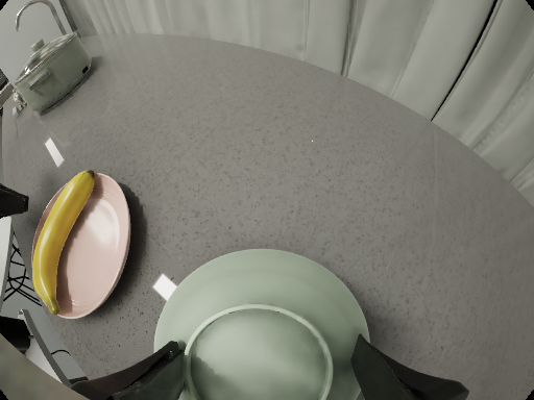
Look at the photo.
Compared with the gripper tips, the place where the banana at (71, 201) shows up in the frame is higher.
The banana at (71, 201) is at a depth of 20.5cm.
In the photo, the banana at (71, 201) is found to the left of the gripper.
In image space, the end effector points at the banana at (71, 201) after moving up.
